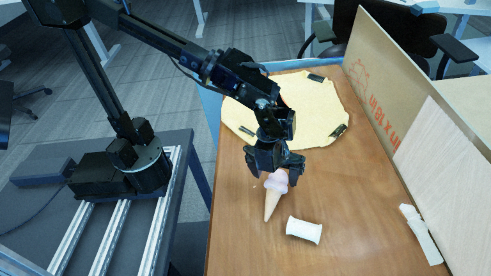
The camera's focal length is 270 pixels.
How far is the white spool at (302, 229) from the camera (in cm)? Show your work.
Real size ~ 5.1 cm
Edges: (287, 225), (320, 234)
Size in pixels = sqrt((320 - 287)**2 + (234 - 225)**2) = 34 px
Depth = focal length * real size / size in pixels = 270 * 5.1 / 34 = 40.5 cm
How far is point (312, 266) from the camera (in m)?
0.392
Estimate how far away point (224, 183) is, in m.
0.522
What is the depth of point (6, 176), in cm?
167.1
